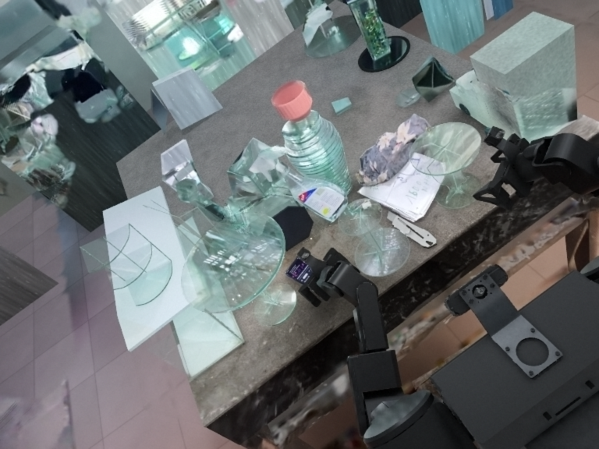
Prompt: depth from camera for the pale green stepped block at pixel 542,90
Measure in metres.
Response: About 1.13 metres

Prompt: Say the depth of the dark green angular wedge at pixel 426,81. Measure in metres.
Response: About 1.50 metres

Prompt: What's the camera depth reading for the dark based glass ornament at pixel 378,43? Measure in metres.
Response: About 1.76 metres

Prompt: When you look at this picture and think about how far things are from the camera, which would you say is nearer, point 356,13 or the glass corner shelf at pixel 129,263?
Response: The glass corner shelf at pixel 129,263

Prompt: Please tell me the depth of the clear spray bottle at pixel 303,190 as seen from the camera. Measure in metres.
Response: About 1.36 metres

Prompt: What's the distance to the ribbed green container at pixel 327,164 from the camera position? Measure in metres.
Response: About 1.34 metres

